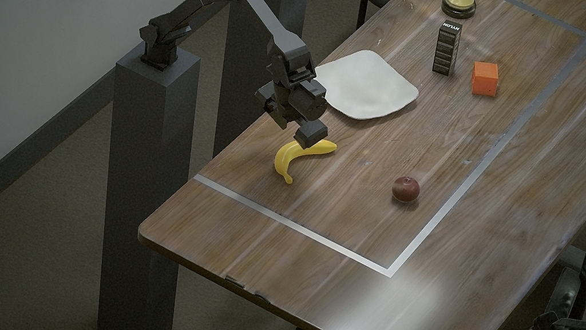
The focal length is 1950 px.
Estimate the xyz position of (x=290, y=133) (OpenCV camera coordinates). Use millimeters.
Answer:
(-4, -70, 4329)

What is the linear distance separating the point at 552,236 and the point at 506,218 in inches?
4.21

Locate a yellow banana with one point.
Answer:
(288, 150)

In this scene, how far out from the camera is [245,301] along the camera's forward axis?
17.010 ft

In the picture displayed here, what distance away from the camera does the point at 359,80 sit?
449.3 centimetres

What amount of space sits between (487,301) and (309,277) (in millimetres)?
367

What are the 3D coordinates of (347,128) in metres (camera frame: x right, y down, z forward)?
(0.121, -0.081, 4.364)

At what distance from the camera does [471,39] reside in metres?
4.675

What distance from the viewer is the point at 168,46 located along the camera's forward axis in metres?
4.415

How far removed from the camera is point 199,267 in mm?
3978

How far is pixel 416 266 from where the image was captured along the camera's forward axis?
13.281 feet

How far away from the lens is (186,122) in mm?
4586

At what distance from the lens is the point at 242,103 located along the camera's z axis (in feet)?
16.502

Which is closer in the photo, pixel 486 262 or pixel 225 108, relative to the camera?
pixel 486 262

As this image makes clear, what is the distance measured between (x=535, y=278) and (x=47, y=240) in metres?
1.683

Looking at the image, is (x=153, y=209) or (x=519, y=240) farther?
(x=153, y=209)

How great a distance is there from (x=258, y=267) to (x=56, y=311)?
122.6 centimetres

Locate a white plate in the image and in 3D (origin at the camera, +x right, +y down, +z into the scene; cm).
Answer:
(371, 83), at (17.9, -18.7, 449.1)

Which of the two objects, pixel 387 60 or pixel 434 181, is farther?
pixel 387 60

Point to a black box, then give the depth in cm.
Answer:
(445, 40), 448.6 cm

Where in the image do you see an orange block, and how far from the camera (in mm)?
(481, 78), 4480 mm
